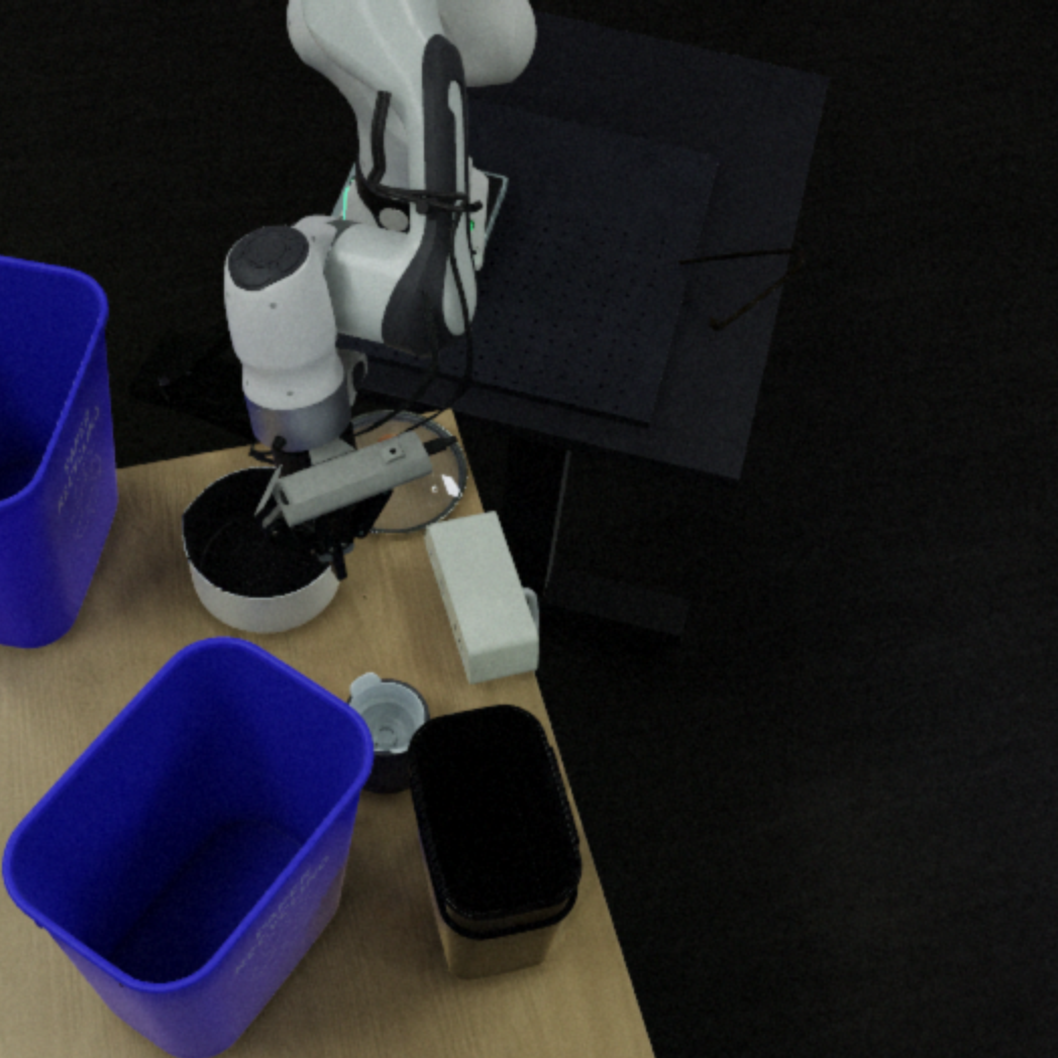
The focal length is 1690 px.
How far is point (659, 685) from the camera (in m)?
2.614
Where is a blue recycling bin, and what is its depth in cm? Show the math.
Pixel: (112, 857)
Edges: (87, 981), (325, 690)
Apparent span = sqrt((325 - 87)^2 + (981 - 690)^2) = 376 px
Actual span: about 30.4 cm
Depth = focal length * actual span / apparent span = 1690 * 30.4 / 376 = 136.6 cm
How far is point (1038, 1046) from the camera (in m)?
2.354
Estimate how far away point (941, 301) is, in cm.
306.8
